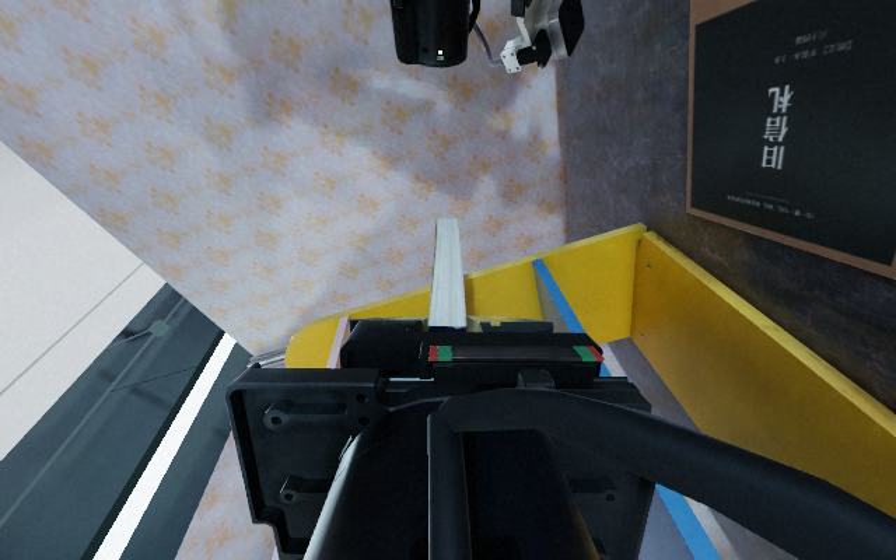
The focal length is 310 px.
the spot at [822, 90] depth along approach from the fingertips:
23 millimetres
the spot at [822, 90] lateral offset from jaws:
194 millimetres to the right
the spot at [745, 290] forward offset from the gripper tips along the gripper's axis:
93 millimetres
side offset from the gripper to the spot at [745, 290]:
251 millimetres to the right
